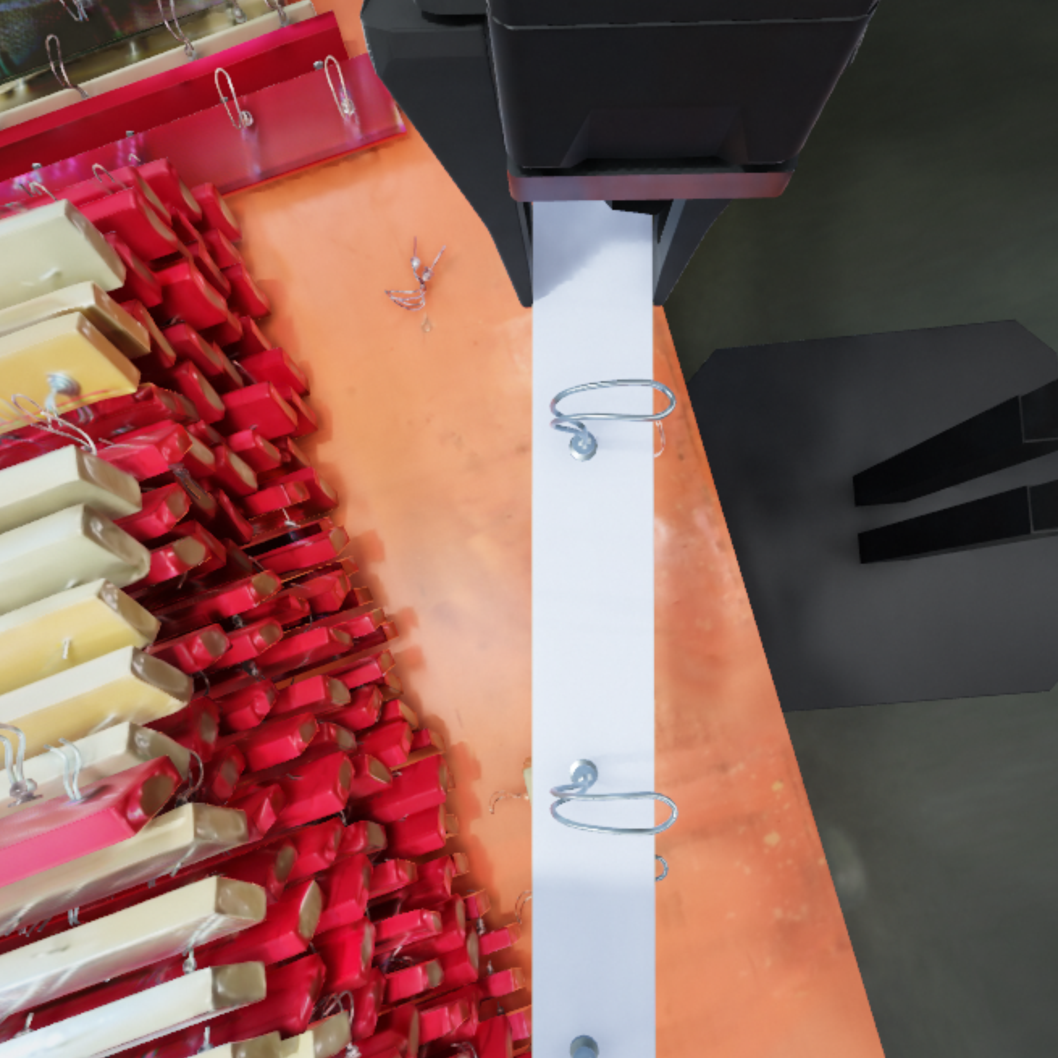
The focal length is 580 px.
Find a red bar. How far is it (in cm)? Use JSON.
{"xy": [68, 837], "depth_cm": 21.3}
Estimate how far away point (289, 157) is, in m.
0.468
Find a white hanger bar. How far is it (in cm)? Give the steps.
Pixel: (583, 650)
Edge pixels: (531, 695), (653, 695)
Size in the image = 653 - 531 = 122 px
Actual size ≈ 3.4 cm
Depth = focal length * actual size / size in the image = 580 * 3.4 / 122 = 16.2 cm
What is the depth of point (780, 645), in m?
0.951
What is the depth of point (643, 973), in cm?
15.9
